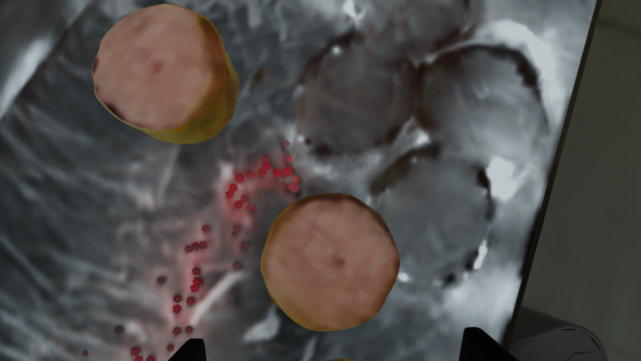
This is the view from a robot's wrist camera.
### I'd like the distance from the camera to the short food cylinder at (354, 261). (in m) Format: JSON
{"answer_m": 0.147}

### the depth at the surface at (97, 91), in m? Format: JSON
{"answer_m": 0.150}

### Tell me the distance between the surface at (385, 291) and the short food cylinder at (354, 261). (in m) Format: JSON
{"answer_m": 0.012}

